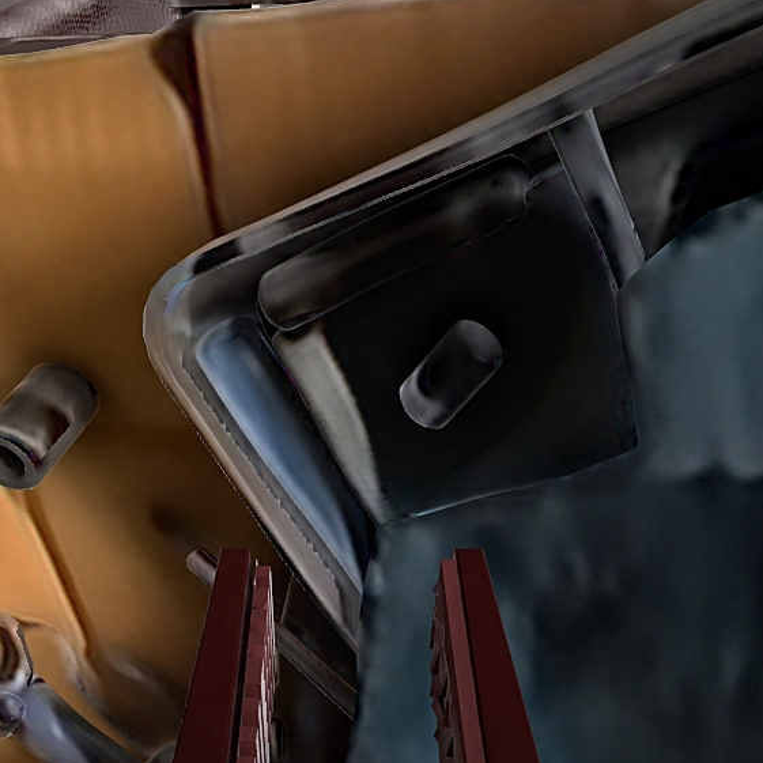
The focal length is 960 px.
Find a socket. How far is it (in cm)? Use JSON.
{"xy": [472, 369], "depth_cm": 19.0}
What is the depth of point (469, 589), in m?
0.125
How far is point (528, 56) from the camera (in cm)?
18.8
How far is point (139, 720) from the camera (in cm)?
37.0
